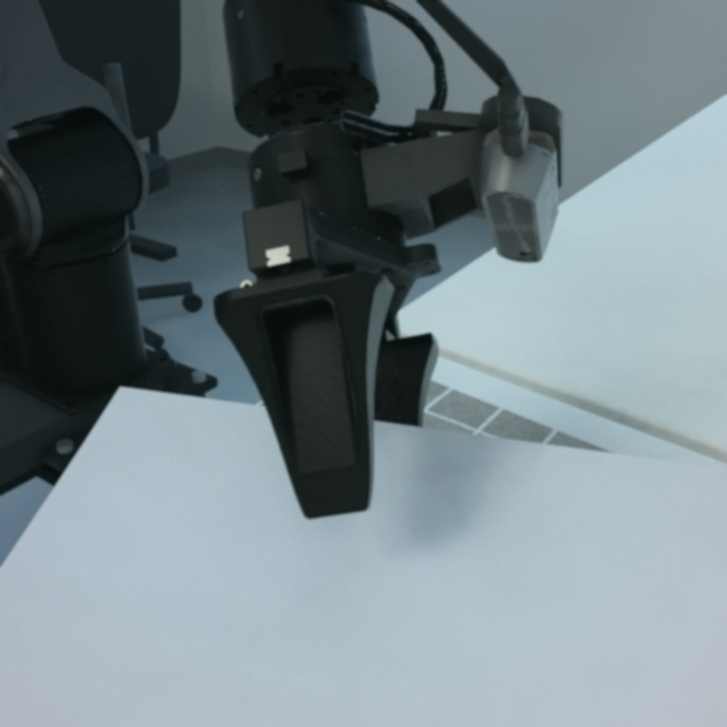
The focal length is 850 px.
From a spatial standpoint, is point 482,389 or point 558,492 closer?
point 558,492

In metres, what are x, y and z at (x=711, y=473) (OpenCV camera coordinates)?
(0.129, 0.041, 0.315)

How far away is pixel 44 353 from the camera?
502 millimetres

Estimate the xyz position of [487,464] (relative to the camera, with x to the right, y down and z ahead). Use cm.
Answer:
(4.8, 3.9, 32.9)

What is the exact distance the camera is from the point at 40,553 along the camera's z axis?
1.049 feet

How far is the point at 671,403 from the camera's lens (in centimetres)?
53.4

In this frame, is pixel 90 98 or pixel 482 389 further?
pixel 482 389

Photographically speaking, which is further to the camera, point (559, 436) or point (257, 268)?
point (559, 436)

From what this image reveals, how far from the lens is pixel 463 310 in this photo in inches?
26.24

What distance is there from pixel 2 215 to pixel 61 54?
1539mm

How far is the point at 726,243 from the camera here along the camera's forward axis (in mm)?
787

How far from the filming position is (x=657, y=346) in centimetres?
60.4

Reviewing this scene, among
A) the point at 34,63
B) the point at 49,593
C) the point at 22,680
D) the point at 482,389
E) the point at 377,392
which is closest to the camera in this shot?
the point at 22,680

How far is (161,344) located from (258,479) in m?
1.912

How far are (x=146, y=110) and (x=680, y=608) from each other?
1.994 meters

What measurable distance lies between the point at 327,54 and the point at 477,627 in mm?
207

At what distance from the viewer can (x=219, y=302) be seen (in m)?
0.264

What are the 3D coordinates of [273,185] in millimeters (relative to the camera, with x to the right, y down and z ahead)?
(-33, -65, 309)

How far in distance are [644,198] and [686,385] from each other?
16.63 inches

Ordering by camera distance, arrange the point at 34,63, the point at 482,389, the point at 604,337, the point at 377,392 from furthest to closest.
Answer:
the point at 604,337, the point at 482,389, the point at 34,63, the point at 377,392

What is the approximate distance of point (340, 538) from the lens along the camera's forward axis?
311 millimetres

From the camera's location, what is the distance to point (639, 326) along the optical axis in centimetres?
63.5

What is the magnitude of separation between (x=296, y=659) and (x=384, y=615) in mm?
32
